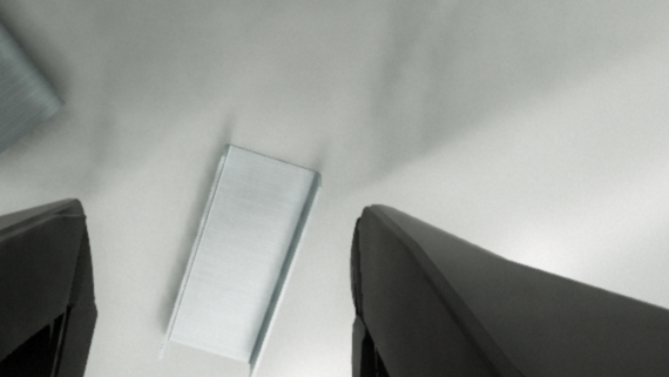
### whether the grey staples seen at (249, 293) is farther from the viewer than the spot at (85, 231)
yes

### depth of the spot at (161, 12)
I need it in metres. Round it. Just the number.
0.11

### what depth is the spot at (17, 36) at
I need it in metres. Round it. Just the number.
0.11

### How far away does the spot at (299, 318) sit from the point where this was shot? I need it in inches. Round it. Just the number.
5

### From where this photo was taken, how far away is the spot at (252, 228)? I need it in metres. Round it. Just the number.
0.11

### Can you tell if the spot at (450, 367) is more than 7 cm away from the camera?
no

